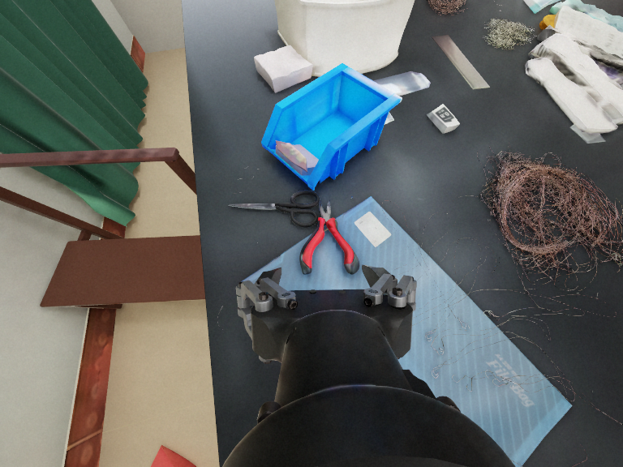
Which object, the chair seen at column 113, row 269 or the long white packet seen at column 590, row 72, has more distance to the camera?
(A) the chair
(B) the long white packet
(A) the chair

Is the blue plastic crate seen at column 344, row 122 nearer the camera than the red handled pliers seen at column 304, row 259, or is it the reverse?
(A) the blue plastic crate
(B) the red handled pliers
(B) the red handled pliers

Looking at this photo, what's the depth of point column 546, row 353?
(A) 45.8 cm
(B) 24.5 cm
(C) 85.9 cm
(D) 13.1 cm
(B) 24.5 cm

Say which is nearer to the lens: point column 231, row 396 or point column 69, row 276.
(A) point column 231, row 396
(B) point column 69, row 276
(A) point column 231, row 396

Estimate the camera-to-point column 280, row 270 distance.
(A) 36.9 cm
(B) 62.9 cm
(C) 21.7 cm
(C) 21.7 cm

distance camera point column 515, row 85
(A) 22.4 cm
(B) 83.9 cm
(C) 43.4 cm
(C) 43.4 cm

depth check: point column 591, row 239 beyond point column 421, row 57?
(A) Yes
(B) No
(B) No

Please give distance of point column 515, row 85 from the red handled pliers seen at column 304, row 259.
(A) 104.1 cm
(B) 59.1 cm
(B) 59.1 cm

